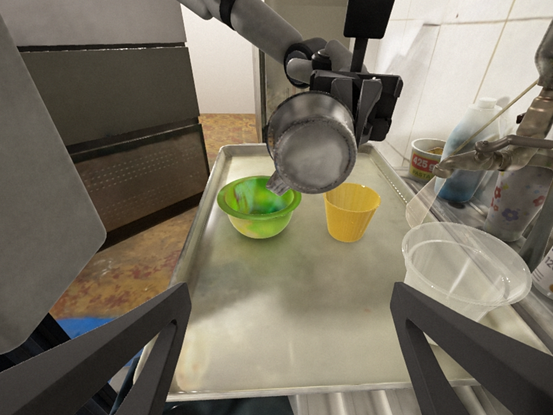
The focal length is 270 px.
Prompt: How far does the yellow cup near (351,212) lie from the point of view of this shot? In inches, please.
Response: 15.3 in

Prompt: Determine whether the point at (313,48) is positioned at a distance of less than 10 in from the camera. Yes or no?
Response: no

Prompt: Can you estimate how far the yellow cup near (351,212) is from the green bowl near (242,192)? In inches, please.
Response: 8.1 in

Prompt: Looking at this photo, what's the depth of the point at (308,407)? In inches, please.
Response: 10.6 in

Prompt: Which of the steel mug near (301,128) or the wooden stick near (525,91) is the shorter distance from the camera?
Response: the steel mug

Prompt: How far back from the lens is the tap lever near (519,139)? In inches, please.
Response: 12.4 in

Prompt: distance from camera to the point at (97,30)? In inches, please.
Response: 48.0 in

